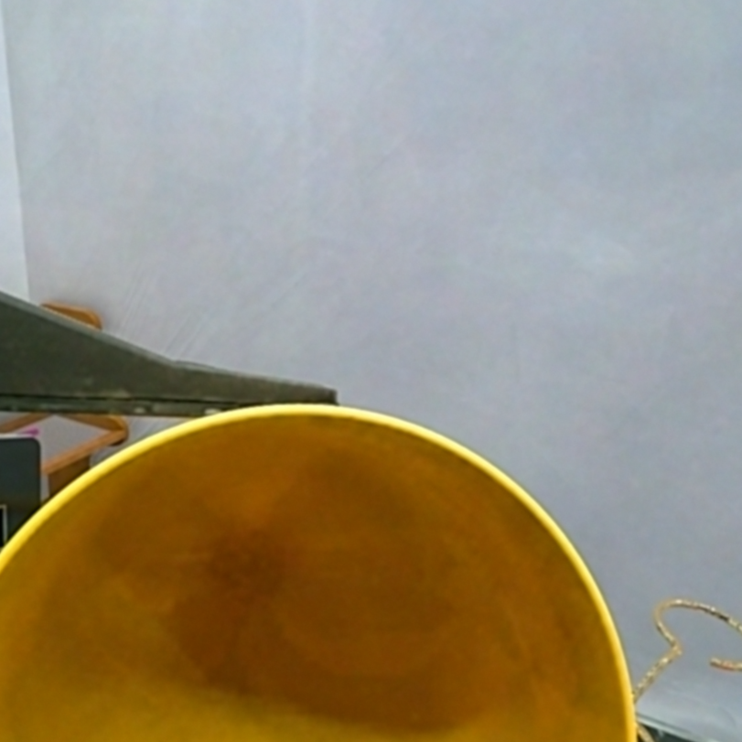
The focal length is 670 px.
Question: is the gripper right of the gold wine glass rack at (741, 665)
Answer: No

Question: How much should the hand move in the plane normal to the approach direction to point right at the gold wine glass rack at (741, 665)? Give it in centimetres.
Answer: Move the gripper 21.2 cm right and 16.1 cm down.

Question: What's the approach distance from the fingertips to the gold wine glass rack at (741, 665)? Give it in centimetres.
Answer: The gold wine glass rack at (741, 665): 16.1 cm.

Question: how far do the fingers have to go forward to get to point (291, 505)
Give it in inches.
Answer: Around 2.5 in to go.

